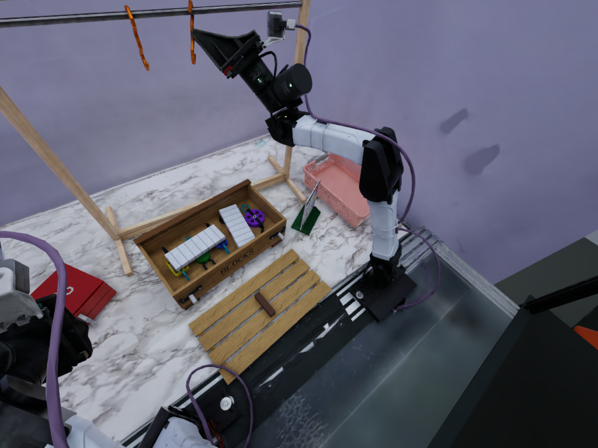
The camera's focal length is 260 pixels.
the holder at pixel (308, 227) distance from lens - 89.1 cm
Distance (the lid at pixel (208, 343), the holder at pixel (308, 227)) - 45.2 cm
foreground pick, the surface at (74, 189) vs the surface at (249, 221) - the surface at (74, 189)
farther from viewpoint the lid at pixel (208, 343) vs the wooden rack at pixel (33, 139) - the lid
dist the wooden rack at pixel (33, 139) to the surface at (249, 221) - 49.6 cm
